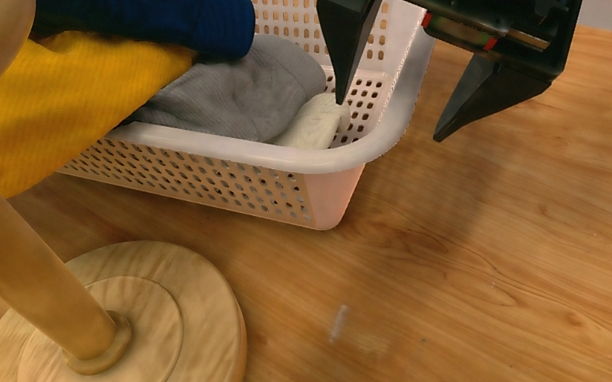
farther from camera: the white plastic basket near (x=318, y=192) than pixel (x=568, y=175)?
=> nope
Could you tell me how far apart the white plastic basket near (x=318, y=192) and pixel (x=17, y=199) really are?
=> ~27.2 cm
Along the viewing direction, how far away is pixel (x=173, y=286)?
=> ~28.2 cm
